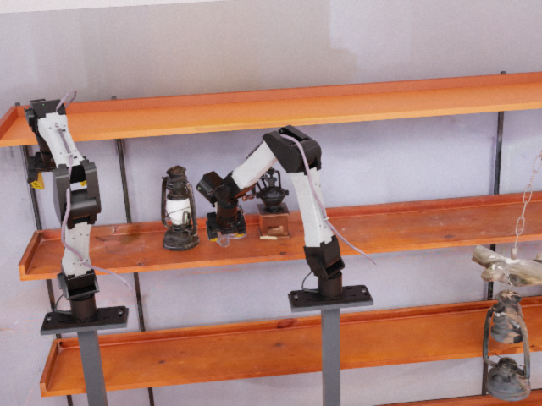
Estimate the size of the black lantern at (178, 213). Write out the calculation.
Physical size ≈ 25.7 cm
Endpoints: (176, 165), (181, 251)
Size in the image = √((181 − 176)² + (251 − 165)²) = 86 px
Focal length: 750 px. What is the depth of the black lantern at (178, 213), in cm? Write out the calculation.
Depth = focal length × physical size / size in the image = 750 × 25.7 / 86 = 224.1 cm
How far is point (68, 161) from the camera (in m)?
1.63
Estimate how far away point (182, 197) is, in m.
2.21
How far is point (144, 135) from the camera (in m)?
2.03
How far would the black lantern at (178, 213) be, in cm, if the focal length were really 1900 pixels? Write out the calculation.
Depth = focal length × physical size / size in the image = 1900 × 25.7 / 86 = 567.8 cm
